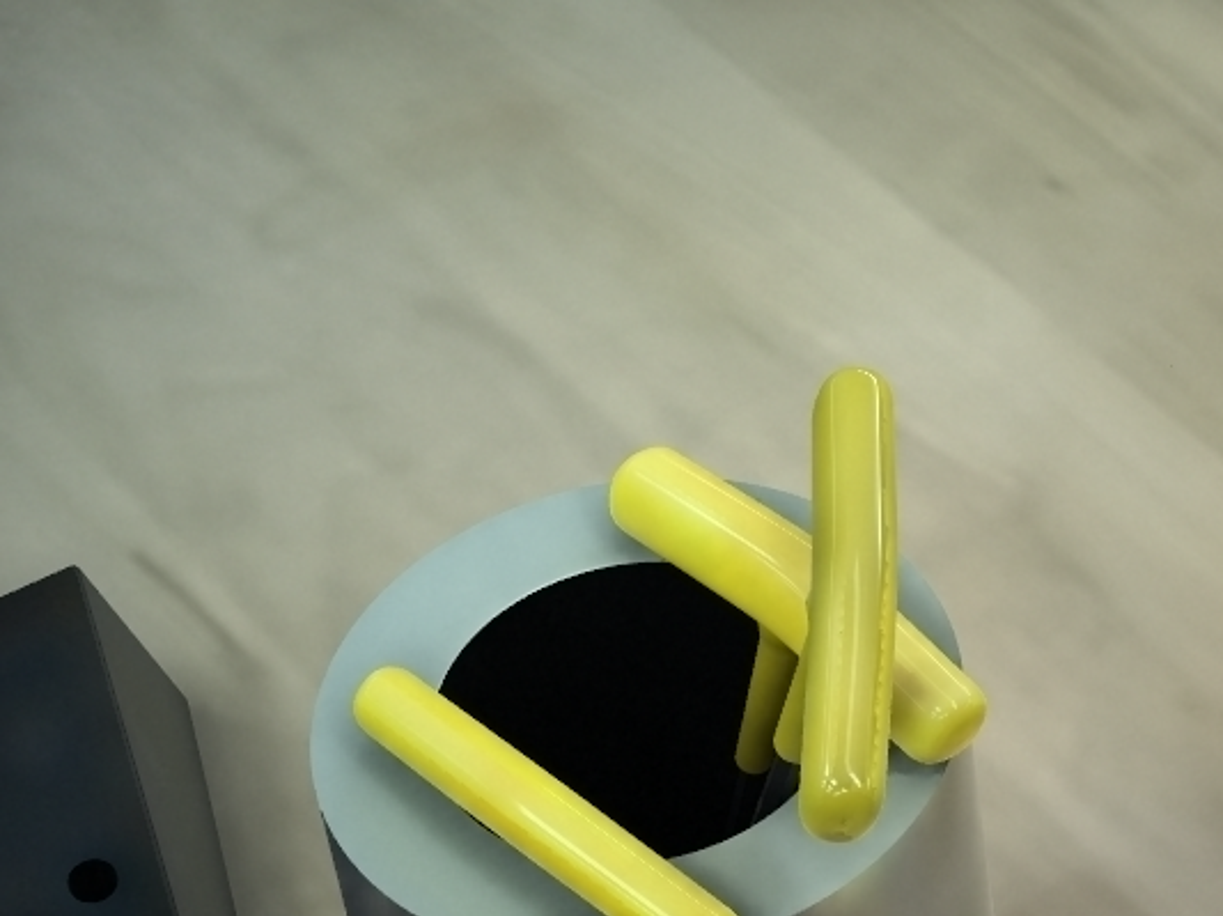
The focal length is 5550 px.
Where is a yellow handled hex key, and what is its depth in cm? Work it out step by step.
Pixel: (625, 882)
Edges: (515, 846), (563, 782)
Size in pixels = √((563 - 515)² + (846 - 782)²) = 80 px
Physical size ≈ 1.2 cm
Depth = focal length · physical size / size in pixels = 5550 · 1.2 / 80 = 83.2 cm
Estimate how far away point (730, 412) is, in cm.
112.2
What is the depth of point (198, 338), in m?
1.157
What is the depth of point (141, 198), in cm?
119.2
